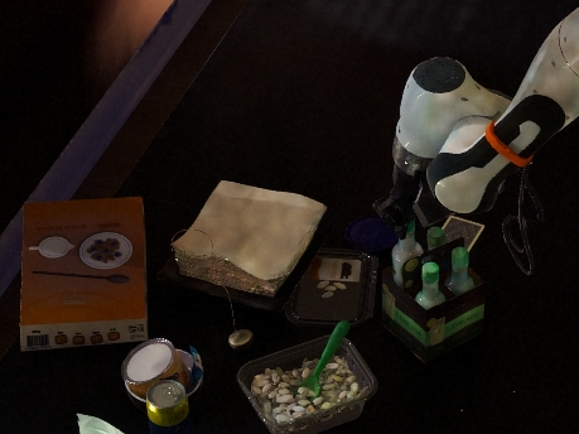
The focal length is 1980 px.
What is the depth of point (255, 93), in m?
3.502
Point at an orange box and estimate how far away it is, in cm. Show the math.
Location: (92, 307)
Endpoints: (21, 275), (146, 272)
Apparent size = √((146 - 21)² + (275 - 272)²) = 125 px
Physical size ≈ 19.1 cm
Distance = focal length × physical size / apparent size = 1980 × 19.1 / 125 = 302.5 cm
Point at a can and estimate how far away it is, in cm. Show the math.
Location: (170, 410)
Endpoints: (150, 429), (190, 424)
Apparent size = √((190 - 150)² + (429 - 424)²) = 40 px
Physical size ≈ 5.7 cm
Distance = focal length × physical size / apparent size = 1980 × 5.7 / 40 = 282.1 cm
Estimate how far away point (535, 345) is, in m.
3.051
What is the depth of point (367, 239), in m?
3.214
